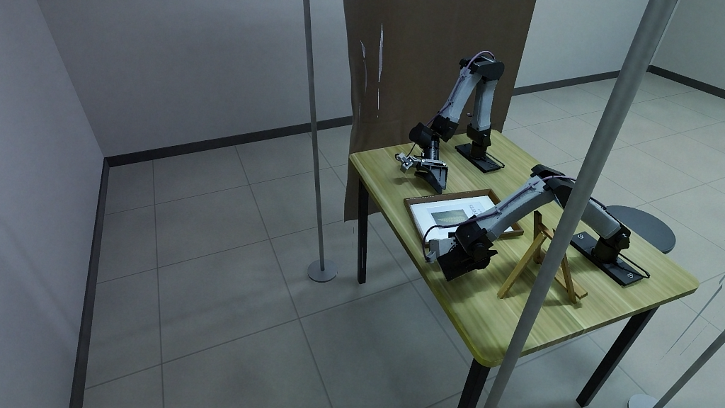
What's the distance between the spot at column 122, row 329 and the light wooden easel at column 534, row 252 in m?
1.79m
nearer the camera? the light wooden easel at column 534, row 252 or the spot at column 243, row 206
The light wooden easel at column 534, row 252
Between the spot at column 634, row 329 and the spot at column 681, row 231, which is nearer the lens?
The spot at column 634, row 329
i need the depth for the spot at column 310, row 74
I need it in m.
1.50m
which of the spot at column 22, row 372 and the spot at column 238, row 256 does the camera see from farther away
The spot at column 238, row 256
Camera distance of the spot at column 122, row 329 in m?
1.84m
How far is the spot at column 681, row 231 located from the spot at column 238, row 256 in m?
2.64m
